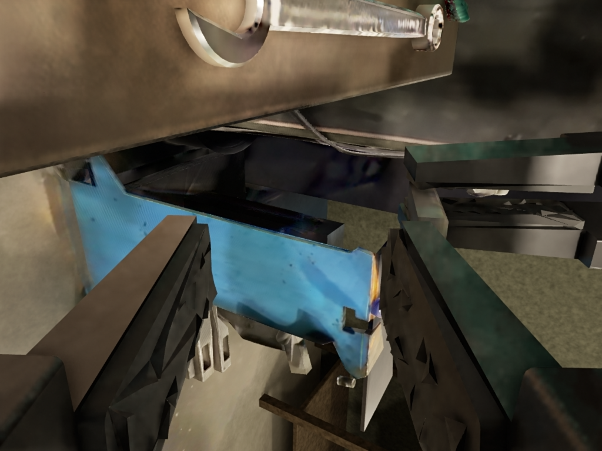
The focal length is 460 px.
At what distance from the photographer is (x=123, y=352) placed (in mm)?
39

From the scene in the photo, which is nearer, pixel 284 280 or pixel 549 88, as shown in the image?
pixel 549 88

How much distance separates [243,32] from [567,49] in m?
0.493

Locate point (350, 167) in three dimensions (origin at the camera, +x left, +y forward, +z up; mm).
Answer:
(-150, 1386, 175)

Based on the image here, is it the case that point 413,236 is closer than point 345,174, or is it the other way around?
point 413,236

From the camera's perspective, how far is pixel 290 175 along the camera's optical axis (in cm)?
150.8

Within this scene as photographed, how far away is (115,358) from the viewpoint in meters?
0.039

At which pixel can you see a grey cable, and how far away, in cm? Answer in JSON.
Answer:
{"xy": [381, 155], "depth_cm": 71.7}

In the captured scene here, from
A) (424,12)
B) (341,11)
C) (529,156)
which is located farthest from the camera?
(424,12)

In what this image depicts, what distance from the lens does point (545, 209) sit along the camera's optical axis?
11.0 centimetres

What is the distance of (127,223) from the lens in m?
1.040

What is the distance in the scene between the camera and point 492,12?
52.9 cm

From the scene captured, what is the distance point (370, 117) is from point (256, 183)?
982mm

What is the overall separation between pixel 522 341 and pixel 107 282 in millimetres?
42

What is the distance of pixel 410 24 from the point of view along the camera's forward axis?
26.2cm

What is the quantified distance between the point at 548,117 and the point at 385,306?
559mm

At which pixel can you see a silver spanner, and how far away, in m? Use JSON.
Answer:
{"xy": [207, 33], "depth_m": 0.130}

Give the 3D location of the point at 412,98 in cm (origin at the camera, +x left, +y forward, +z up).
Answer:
(-14.8, 60.7, 16.9)

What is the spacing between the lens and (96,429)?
0.108 ft

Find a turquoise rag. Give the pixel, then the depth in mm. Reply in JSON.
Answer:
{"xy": [454, 11], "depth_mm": 342}
